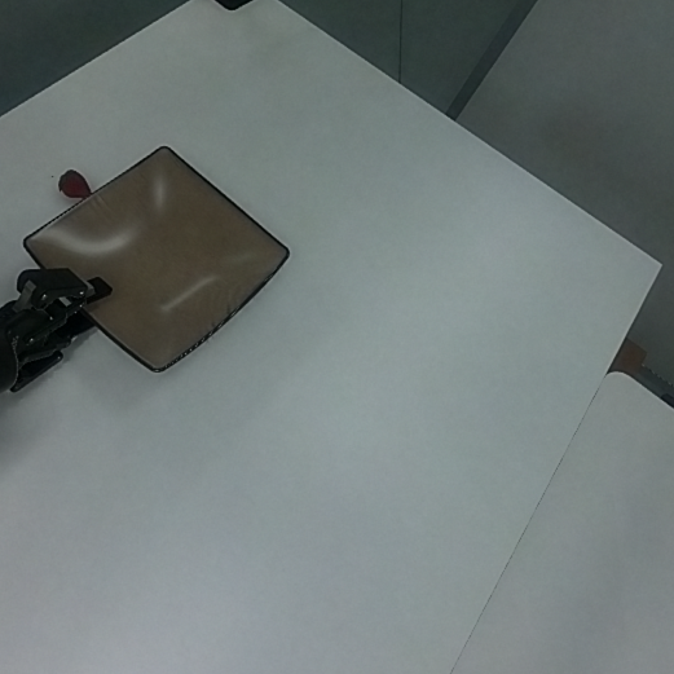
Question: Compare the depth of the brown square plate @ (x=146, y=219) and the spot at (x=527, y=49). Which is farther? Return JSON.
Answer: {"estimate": "spot at (x=527, y=49)"}

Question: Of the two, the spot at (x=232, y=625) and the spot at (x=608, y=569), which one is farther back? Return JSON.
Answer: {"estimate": "spot at (x=608, y=569)"}

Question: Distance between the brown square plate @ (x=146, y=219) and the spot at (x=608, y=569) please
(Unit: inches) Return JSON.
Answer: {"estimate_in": 25.1}

